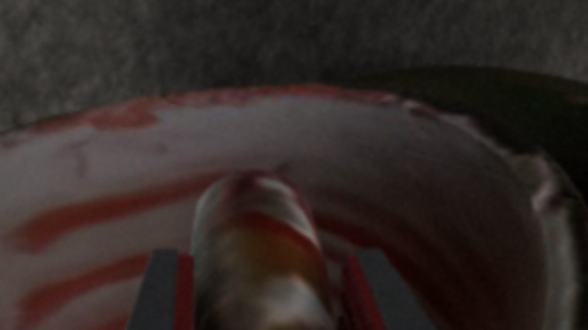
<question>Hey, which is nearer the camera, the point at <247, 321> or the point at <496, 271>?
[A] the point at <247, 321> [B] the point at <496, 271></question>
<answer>A</answer>
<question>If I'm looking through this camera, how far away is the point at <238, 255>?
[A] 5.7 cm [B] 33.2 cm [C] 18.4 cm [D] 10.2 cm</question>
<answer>C</answer>
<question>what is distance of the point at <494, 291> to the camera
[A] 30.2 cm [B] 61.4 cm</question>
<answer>A</answer>
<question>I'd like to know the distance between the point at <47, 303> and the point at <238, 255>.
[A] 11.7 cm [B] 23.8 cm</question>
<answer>B</answer>
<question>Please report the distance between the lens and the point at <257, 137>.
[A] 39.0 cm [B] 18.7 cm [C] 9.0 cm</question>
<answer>A</answer>
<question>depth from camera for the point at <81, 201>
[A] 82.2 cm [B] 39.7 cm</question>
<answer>B</answer>
